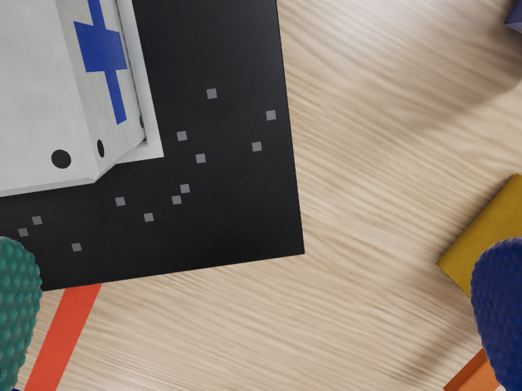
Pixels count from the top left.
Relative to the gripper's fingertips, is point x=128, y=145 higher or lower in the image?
higher
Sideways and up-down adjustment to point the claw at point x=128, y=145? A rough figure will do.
left: 3 cm, up: 1 cm
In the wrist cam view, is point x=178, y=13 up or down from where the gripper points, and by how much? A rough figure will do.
up: 4 cm
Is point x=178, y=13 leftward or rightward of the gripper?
left
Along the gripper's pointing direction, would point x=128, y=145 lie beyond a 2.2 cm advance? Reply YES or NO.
YES
